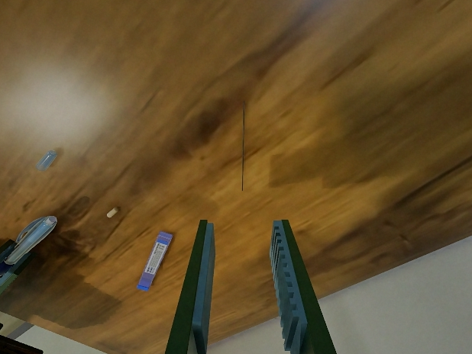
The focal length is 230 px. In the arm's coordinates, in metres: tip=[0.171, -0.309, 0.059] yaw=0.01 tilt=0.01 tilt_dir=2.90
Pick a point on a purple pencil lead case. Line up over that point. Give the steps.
Purple pencil lead case: at (160, 242)
Where the gripper would land: (242, 187)
Error right in the image ≈ -0.063 m
Error up in the image ≈ -0.049 m
Image right, in the arm's axes = (cos(yaw), sin(yaw)) = (cos(0.01), sin(0.01)) = (1.000, 0.010)
Image up, in the arm's axes = (-sin(yaw), cos(yaw)) = (-0.010, 1.000)
Move = error right · image right + error up · image up = -0.063 · (1.000, 0.010) + (-0.049) · (-0.010, 1.000) = (-0.063, -0.050) m
Goal = tip + move = (0.171, -0.309) + (-0.063, -0.050) = (0.108, -0.359) m
Length of the move = √((-0.063)² + (-0.050)²) = 0.080 m
Lined up to begin with (within 0.02 m)? 0.080 ≥ 0.02, so no
